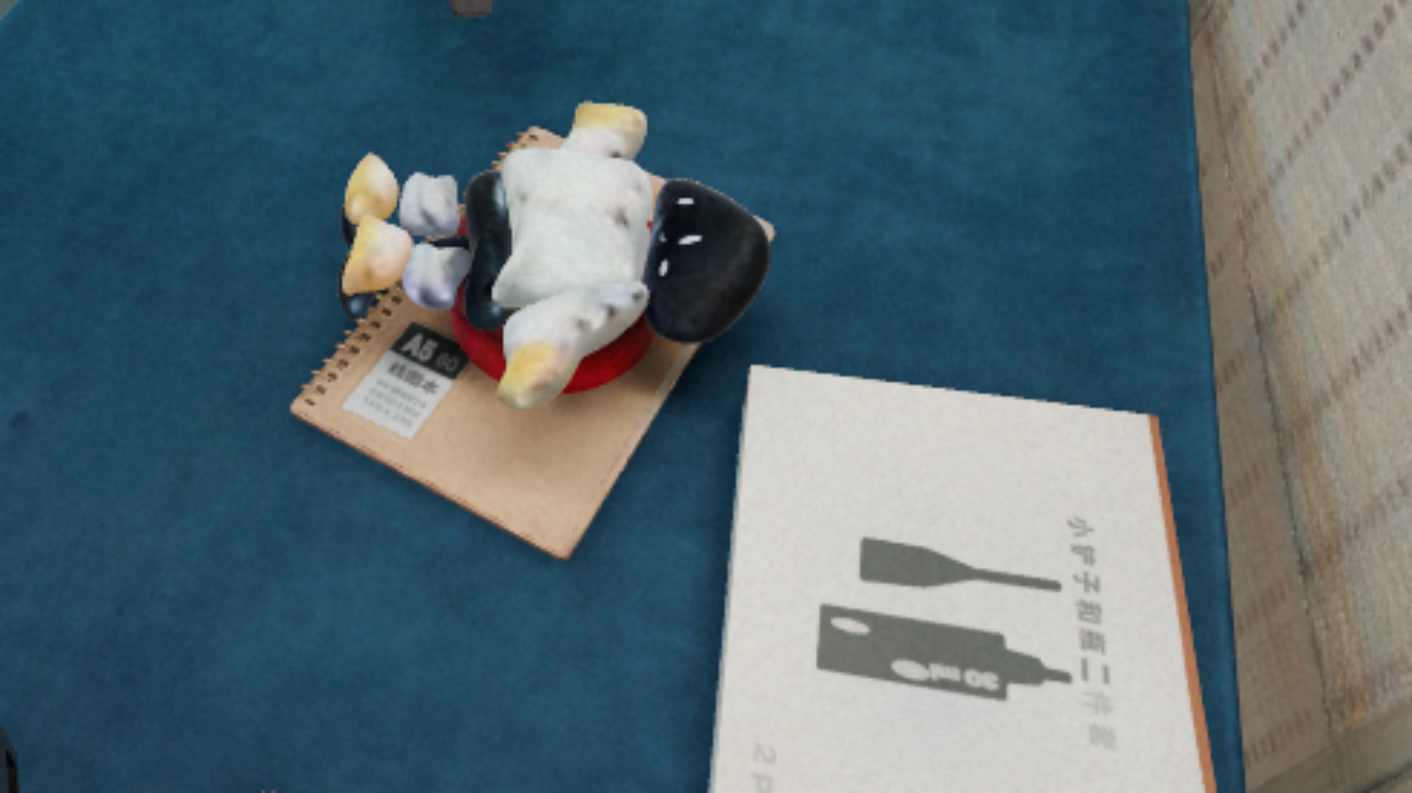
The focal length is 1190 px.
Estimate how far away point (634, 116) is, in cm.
57.9
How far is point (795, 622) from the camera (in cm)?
44.9
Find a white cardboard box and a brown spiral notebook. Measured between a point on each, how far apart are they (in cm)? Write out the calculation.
White cardboard box: at (938, 676), depth ≈ 43.6 cm
Brown spiral notebook: at (547, 484), depth ≈ 52.4 cm
Difference across the image ≈ 15.4 cm
Depth difference = 52.4 - 43.6 = 8.8 cm
Distance = sqrt(difference across the image^2 + depth difference^2) = sqrt(15.4^2 + 8.8^2) = 17.7 cm
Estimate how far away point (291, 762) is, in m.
0.455
